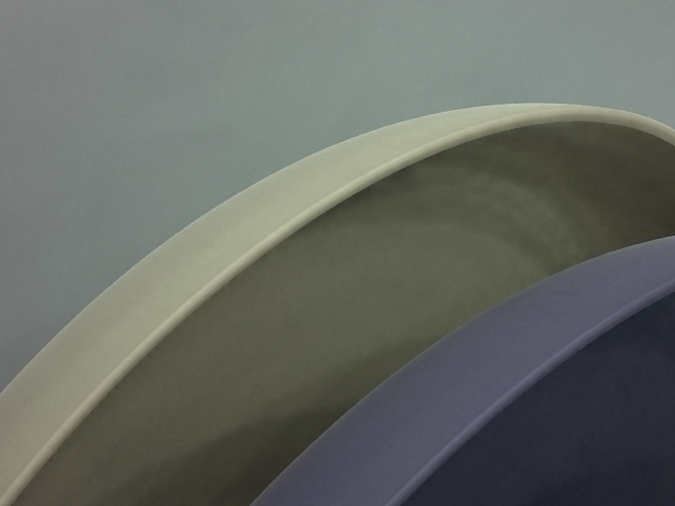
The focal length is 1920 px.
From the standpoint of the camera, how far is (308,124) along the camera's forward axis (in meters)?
0.360

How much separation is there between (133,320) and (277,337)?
0.176 ft

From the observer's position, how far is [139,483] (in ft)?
0.855

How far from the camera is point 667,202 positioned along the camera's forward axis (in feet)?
1.004

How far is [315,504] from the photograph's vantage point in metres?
0.200

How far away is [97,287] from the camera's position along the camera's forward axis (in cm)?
34.6

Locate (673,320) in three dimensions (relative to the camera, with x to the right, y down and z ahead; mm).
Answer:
(48, 10, 272)

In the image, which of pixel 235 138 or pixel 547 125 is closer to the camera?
pixel 547 125

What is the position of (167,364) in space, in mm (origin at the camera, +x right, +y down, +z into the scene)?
(-22, 15, 253)

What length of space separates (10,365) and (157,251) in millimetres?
119

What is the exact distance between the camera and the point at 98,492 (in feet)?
0.837

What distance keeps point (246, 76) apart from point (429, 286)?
7.0 cm

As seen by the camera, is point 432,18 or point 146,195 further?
point 432,18

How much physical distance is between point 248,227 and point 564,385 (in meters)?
0.058

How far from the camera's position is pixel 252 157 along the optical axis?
355 mm

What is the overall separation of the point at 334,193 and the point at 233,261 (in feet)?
0.052

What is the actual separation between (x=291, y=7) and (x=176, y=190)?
0.039m

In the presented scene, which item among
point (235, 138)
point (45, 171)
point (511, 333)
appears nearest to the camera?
point (511, 333)

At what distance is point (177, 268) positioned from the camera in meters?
0.222

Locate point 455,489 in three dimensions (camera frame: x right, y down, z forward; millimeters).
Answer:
(15, 31, 250)

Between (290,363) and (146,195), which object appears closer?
(290,363)

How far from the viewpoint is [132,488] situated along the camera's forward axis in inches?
10.24

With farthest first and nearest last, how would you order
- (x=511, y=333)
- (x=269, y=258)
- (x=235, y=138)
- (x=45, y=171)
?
(x=235, y=138), (x=45, y=171), (x=269, y=258), (x=511, y=333)
